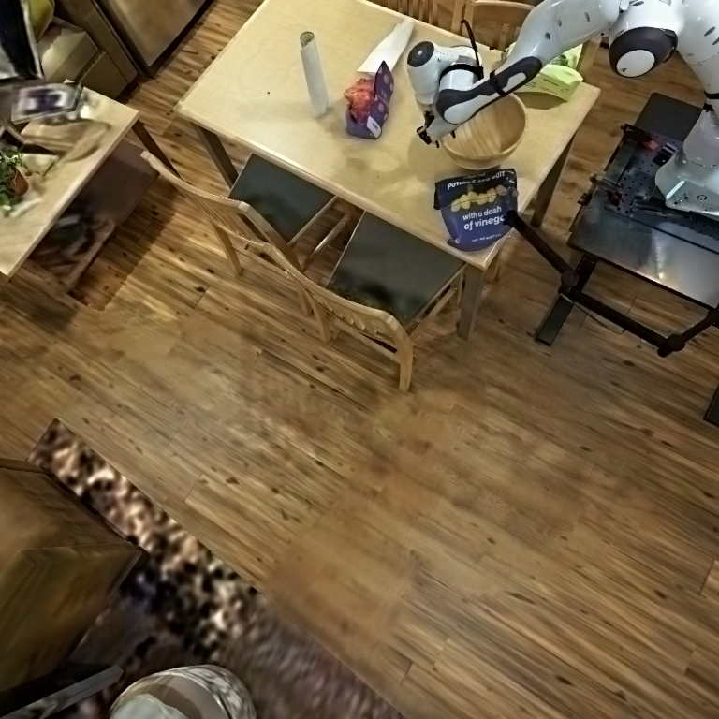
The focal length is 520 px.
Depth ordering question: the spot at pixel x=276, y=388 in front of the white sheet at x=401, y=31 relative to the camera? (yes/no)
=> No.
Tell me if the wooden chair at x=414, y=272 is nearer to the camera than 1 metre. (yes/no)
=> No.
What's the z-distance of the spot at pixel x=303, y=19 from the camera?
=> 1.98 metres.
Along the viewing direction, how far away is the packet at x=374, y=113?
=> 1.73 metres.
